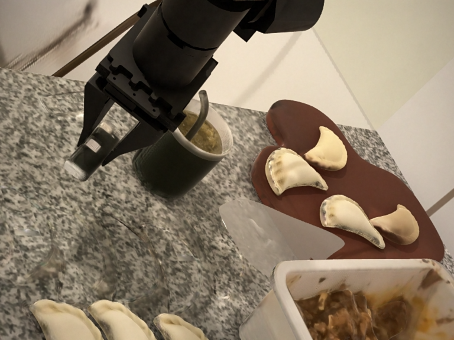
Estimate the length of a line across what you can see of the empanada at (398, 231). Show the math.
Real size ~ 4.4 cm
Opposite edges: (389, 214), (406, 244)
Apparent size = sqrt((406 - 389)**2 + (244 - 214)**2) = 34 px
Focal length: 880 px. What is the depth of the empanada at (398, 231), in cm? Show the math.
Depth = focal length * real size / apparent size = 880 * 4.4 / 34 = 113.9 cm
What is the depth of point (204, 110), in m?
0.832
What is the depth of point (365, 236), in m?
1.070
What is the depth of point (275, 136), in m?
1.127
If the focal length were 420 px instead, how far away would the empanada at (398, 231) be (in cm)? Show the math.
Depth = focal length * real size / apparent size = 420 * 4.4 / 34 = 54.4 cm
